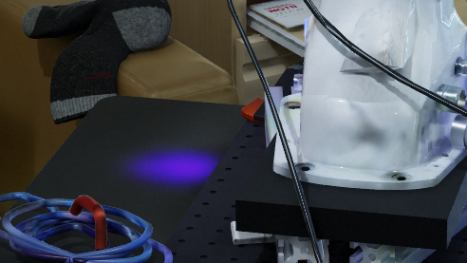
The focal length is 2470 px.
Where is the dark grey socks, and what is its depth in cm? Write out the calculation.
Position in the image: (94, 62)
Opposite edges: (55, 63), (171, 23)
Span in the image = sqrt((171 - 55)**2 + (63 - 23)**2) = 123 px
True span ~ 12.8 cm
Distance = focal length * true span / span in the image = 2470 * 12.8 / 123 = 257.0 cm
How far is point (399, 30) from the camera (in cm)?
200.3
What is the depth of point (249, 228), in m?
1.957
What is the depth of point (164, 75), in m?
2.507
